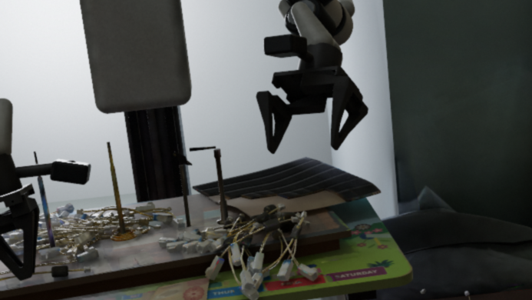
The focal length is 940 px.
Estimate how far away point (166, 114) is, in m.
1.77
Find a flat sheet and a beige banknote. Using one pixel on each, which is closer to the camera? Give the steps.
Flat sheet: pixel (325, 195), depth ≈ 130.6 cm
Beige banknote: pixel (163, 298), depth ≈ 108.9 cm
Compare the depths: 108.9 < 130.6
Closer to the camera: beige banknote
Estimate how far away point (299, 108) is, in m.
1.26
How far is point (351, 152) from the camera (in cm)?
283.8
